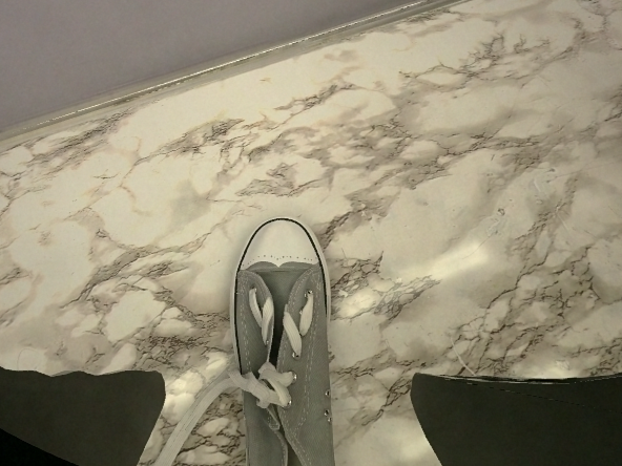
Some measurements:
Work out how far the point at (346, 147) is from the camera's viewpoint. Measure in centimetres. 36.1 cm.
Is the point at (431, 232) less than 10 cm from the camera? No.
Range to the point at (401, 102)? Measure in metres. 0.387 m.
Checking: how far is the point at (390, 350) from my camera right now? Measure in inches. 11.2 in.
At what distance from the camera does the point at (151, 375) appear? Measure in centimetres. 9.7 cm.
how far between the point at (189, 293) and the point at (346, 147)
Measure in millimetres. 232 mm.
